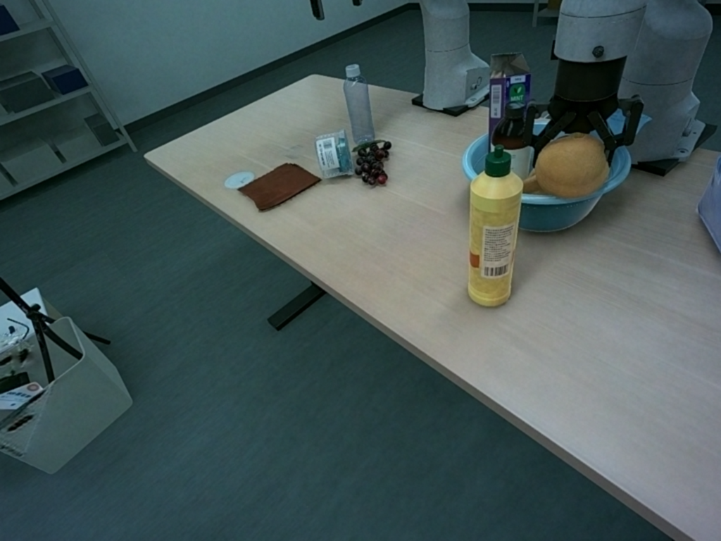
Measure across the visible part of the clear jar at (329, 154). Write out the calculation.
Real size ≈ 9.2 cm
Opposite edges: (325, 134), (334, 176)
Apparent size = √((334 − 325)² + (176 − 134)²) = 43 px
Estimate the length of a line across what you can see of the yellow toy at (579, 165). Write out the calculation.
Real size ≈ 10.0 cm
Opposite edges: (536, 161), (609, 169)
Apparent size = √((609 − 536)² + (169 − 161)²) = 73 px
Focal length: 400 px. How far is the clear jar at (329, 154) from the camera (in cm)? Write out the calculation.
Depth = focal length × real size / apparent size = 400 × 9.2 / 43 = 85.6 cm
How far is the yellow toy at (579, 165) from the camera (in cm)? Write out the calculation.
Depth = focal length × real size / apparent size = 400 × 10.0 / 73 = 54.8 cm
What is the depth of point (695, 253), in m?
0.595
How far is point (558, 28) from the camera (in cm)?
47.7
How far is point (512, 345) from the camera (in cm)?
53.5
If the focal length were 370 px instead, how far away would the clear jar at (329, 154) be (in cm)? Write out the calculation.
Depth = focal length × real size / apparent size = 370 × 9.2 / 43 = 79.2 cm
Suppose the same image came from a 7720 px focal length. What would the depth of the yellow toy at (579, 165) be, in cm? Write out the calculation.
Depth = focal length × real size / apparent size = 7720 × 10.0 / 73 = 1057.5 cm
